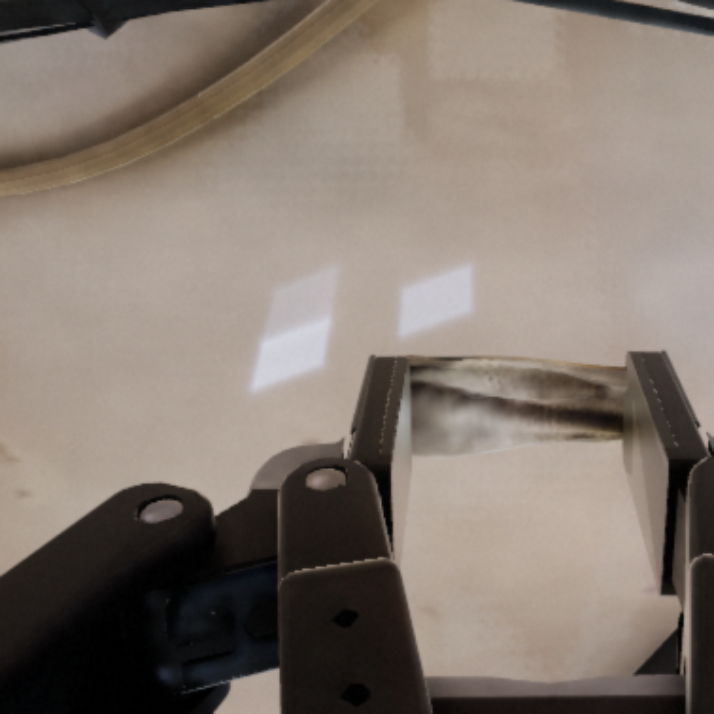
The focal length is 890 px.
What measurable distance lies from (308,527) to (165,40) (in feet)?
0.34

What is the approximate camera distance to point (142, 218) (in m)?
0.20

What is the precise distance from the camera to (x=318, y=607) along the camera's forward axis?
0.09 m

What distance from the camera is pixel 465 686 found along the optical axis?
0.09 meters

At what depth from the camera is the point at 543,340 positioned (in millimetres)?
212

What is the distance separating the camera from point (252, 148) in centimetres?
18.0

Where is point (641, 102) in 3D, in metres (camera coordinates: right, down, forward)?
(0.055, -0.049, 0.163)

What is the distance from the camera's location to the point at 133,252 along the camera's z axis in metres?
0.20

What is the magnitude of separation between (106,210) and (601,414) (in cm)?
11.1

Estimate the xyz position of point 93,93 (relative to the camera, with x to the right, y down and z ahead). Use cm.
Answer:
(-5.0, -5.1, 17.4)

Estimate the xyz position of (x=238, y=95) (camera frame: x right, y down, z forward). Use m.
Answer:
(-0.021, -0.048, 0.164)

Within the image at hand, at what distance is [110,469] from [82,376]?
1.44 inches

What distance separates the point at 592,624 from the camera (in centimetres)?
30.3

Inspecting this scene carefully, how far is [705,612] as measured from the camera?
0.264 ft

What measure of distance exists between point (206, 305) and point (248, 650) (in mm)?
112

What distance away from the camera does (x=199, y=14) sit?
160 mm

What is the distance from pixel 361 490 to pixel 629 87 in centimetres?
9.8
